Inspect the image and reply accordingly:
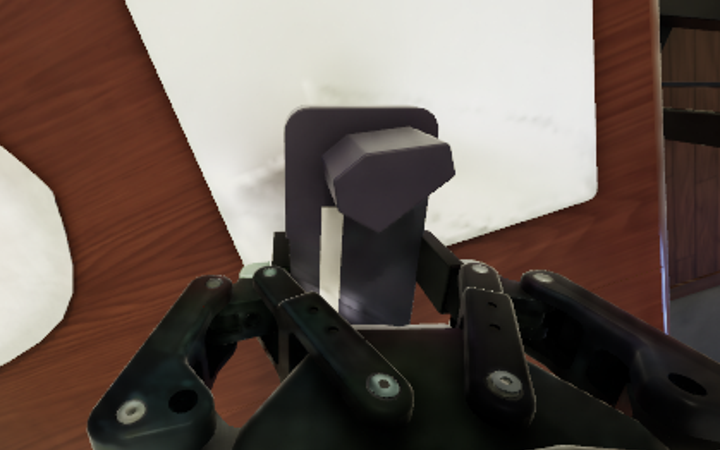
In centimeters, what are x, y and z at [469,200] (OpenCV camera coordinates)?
(5.6, -1.4, 20.7)

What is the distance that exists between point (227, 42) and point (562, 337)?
177 millimetres

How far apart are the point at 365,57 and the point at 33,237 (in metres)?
0.21

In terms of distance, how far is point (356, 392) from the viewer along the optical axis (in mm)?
69

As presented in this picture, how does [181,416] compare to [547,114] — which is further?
[547,114]

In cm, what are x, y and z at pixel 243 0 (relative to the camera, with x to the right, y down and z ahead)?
(-5.4, -10.1, 14.6)

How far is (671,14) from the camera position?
0.77m

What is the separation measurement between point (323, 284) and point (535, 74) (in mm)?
144

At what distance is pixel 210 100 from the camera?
15.7 cm

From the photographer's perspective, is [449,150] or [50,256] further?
[50,256]

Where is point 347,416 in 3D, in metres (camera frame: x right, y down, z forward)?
(-0.004, 0.038, 0.070)

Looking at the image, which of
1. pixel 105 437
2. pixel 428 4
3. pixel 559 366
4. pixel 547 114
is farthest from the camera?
pixel 547 114

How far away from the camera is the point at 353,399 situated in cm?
6.9

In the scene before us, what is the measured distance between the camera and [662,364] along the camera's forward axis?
0.09 meters

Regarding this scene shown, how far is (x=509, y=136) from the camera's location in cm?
19.7

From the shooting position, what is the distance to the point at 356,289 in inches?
6.46

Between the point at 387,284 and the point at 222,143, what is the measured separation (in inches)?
4.23

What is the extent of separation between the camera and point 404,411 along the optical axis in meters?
0.07

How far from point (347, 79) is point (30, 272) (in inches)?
8.44

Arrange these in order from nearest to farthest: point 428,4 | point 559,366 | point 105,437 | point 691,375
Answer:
point 105,437
point 691,375
point 559,366
point 428,4

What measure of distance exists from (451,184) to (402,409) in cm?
15.0

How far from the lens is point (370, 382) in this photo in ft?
0.23
